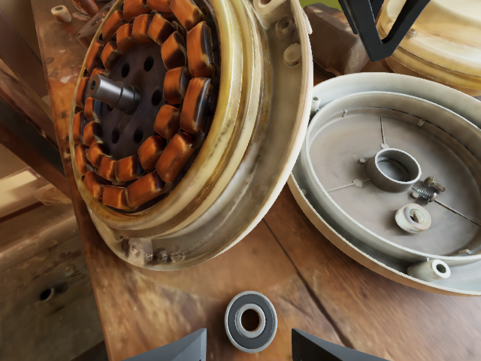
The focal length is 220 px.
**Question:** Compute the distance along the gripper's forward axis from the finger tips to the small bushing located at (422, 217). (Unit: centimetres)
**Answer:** 4.7 centimetres

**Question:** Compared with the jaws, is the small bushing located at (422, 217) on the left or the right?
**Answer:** Right

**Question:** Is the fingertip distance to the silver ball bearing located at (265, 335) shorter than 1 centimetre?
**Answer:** No

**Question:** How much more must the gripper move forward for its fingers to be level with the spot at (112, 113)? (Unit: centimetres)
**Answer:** 1.5 centimetres

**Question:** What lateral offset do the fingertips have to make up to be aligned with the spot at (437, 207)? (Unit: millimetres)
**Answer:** Right: 154 millimetres

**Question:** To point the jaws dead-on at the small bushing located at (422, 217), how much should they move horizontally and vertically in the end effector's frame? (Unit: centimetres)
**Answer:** Right: 13.1 centimetres, up: 5.9 centimetres

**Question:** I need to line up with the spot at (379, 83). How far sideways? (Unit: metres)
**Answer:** Right: 0.137 metres

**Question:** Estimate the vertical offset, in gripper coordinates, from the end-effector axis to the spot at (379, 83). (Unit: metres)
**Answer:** Up: 0.189 metres

